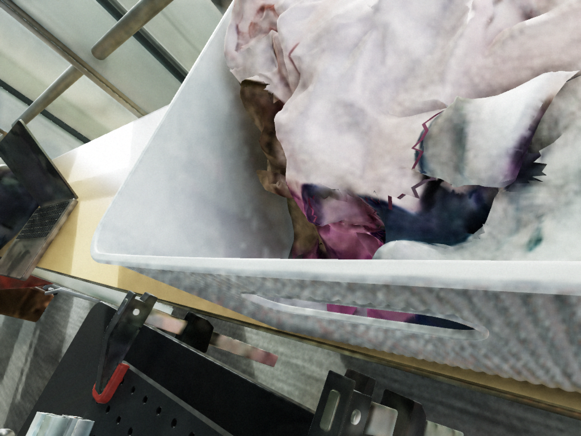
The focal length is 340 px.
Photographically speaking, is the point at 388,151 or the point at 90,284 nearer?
the point at 388,151

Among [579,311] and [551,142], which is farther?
[551,142]

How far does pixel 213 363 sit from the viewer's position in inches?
11.40

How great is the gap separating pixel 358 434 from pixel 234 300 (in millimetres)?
92

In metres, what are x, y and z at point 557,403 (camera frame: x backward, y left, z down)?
(-0.164, -0.128, 0.089)

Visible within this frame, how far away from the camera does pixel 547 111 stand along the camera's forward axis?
0.13 meters

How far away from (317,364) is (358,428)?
976mm

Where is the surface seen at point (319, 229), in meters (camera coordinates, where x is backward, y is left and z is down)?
(-0.230, -0.020, 0.008)

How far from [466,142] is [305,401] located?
1.09 meters

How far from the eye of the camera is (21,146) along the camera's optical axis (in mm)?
870

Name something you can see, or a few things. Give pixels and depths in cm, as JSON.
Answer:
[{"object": "laptop", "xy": [50, 212], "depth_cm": 93.8}]

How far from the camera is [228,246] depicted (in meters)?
0.26

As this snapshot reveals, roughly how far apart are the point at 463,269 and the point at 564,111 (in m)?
0.10

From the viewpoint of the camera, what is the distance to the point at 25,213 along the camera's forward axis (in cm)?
110.6

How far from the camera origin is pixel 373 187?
0.472 ft

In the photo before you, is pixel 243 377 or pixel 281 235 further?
pixel 281 235

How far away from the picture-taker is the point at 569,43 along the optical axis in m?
0.12

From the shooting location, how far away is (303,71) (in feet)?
0.56
